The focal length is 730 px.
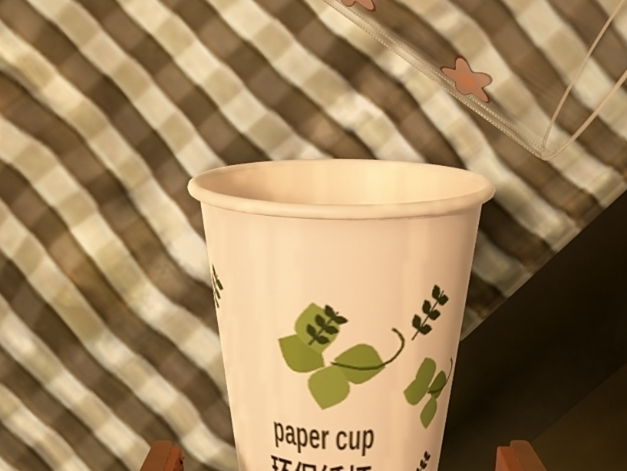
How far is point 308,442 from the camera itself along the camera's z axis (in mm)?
163

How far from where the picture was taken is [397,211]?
14.3cm

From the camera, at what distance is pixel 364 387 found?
15.8 cm

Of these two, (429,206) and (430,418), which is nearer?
(429,206)

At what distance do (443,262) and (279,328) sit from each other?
0.038 meters

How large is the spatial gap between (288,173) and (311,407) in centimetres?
7.3

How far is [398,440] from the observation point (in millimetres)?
165

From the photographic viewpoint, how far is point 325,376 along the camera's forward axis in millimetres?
157

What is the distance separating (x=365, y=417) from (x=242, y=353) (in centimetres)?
3.1

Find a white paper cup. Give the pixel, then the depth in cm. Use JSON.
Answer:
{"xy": [317, 320], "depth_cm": 15.3}

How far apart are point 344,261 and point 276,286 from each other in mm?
16

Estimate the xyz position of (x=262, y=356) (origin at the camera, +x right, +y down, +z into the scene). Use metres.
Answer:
(-0.011, 0.027, 0.161)

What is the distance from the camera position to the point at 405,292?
0.153 meters

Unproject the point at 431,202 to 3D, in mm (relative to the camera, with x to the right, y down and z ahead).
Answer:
(24, -7, 147)

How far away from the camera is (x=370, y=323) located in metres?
0.153

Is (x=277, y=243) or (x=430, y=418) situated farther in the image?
(x=430, y=418)

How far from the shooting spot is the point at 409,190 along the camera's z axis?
0.204m
